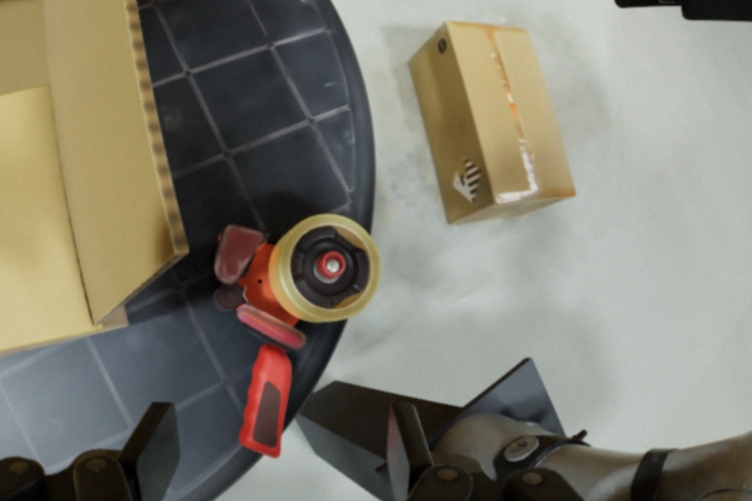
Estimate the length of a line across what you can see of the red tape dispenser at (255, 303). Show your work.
Actual span ≈ 19.2 cm
Edge pixels: (240, 226), (281, 435)
Span in pixels = sqrt((281 - 240)^2 + (435 - 226)^2) = 213 px
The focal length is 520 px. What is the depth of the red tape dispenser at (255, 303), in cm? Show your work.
Depth = focal length * actual span / span in pixels = 520 * 19.2 / 213 = 46.9 cm
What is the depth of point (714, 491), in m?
0.24
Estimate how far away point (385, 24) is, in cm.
145.8
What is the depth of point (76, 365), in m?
0.44
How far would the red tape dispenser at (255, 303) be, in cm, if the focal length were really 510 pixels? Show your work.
Depth = focal length * actual span / span in pixels = 510 * 19.2 / 213 = 46.0 cm
